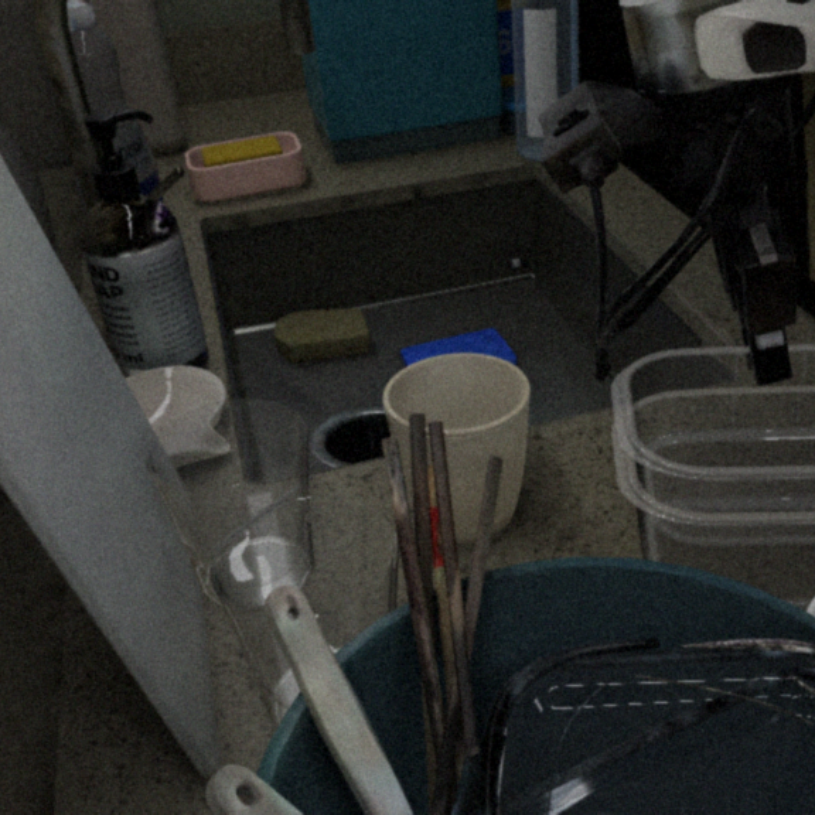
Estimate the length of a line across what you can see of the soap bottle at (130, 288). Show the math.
Physical size ≈ 7.4 cm
Edge pixels: (96, 297), (190, 275)
Size in pixels = √((190 − 96)² + (297 − 275)²) = 97 px
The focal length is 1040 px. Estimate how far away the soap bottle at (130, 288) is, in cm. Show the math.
Depth = focal length × physical size / size in pixels = 1040 × 7.4 / 97 = 79.3 cm
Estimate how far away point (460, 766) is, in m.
0.44
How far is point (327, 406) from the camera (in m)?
1.10
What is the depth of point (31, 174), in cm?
86.0
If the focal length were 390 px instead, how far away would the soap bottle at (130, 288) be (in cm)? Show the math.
Depth = focal length × physical size / size in pixels = 390 × 7.4 / 97 = 29.8 cm
